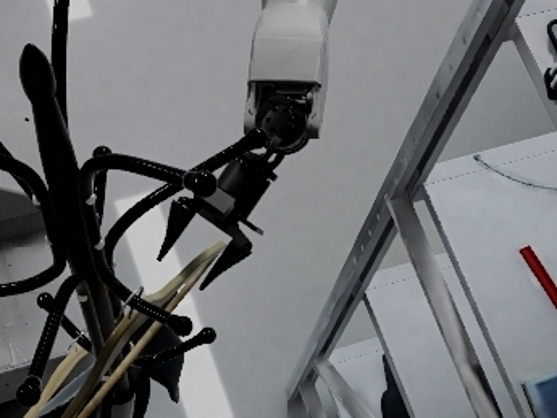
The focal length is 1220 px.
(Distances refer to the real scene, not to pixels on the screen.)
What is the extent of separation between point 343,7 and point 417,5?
0.200m

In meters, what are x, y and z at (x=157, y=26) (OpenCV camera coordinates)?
(-0.306, -0.462, 3.080)

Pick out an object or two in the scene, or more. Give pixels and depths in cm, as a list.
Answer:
- black coat rack [71,210]: 117.4 cm
- metal shelving rack [443,370]: 213.0 cm

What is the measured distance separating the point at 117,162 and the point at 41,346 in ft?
0.687

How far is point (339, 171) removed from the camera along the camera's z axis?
2973mm

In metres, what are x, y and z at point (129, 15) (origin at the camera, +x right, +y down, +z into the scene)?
(-0.376, -0.491, 3.083)

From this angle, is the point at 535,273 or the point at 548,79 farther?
the point at 535,273

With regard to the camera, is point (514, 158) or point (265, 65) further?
point (514, 158)

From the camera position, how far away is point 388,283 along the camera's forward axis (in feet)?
7.170

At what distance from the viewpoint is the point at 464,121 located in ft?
10.121

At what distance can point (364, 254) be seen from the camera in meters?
1.990

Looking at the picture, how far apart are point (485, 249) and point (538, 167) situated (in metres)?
0.166

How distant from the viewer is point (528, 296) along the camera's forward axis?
1.744 metres

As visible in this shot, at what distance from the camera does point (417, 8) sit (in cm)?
321.6

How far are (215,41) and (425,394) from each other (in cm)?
129.4

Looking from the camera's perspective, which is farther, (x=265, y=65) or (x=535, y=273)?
(x=535, y=273)

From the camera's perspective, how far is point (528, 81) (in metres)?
3.165

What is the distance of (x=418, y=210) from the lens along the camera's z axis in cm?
295.8
